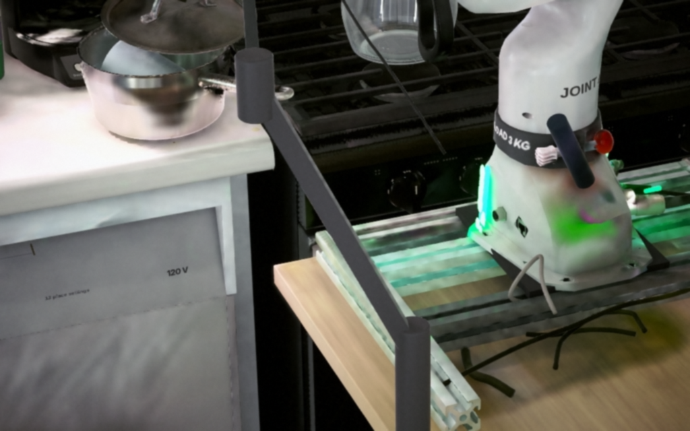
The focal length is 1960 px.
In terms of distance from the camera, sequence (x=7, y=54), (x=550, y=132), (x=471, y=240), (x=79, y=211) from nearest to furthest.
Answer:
(x=550, y=132) < (x=471, y=240) < (x=79, y=211) < (x=7, y=54)

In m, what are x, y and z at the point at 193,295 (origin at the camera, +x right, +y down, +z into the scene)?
(-0.193, 0.103, 2.499)

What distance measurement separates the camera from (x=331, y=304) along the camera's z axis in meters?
2.179

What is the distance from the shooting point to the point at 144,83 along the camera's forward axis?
2.359 metres

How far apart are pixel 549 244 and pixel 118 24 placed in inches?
25.61

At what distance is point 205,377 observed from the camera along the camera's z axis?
255.9cm

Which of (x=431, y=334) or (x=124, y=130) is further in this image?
(x=124, y=130)

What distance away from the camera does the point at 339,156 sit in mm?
2387

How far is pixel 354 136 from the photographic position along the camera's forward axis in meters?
2.418

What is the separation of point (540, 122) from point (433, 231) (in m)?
0.206

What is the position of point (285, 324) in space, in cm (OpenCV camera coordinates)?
(-8.0, 14.6, 262.0)

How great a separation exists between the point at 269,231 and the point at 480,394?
2.180 feet

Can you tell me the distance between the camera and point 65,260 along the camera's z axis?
243.8 centimetres

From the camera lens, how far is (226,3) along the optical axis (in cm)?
249.0

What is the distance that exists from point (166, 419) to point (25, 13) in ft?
1.927

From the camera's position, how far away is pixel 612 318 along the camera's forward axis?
2141 millimetres
